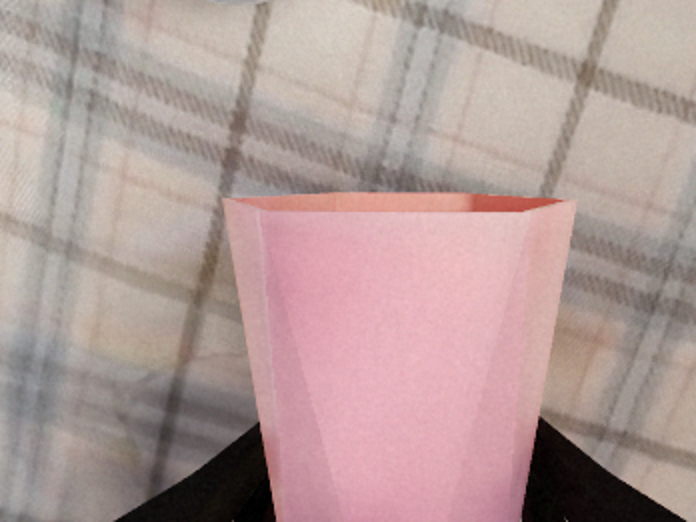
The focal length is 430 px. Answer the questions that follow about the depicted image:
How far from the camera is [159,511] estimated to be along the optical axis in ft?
0.229

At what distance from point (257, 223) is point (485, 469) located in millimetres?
54

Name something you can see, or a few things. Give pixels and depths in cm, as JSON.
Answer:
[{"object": "pink faceted cup", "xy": [385, 385], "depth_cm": 6.4}]

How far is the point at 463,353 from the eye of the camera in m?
0.061

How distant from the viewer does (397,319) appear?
0.062 meters

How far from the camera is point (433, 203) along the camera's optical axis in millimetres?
117

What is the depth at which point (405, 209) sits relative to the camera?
4.67 inches

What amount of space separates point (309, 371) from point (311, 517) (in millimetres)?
32

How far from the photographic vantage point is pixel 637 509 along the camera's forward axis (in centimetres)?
5.9

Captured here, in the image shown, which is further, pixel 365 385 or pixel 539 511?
pixel 539 511

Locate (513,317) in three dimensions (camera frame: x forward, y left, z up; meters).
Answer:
(0.060, -0.024, -0.008)

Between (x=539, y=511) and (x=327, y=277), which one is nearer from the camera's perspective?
(x=327, y=277)

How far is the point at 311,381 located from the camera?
6.6 cm

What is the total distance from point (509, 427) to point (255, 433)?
0.057 meters

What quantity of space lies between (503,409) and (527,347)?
11mm

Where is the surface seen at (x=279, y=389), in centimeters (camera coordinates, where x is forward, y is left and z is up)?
(7.1, 1.1, -2.1)

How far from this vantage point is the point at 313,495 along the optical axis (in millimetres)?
75
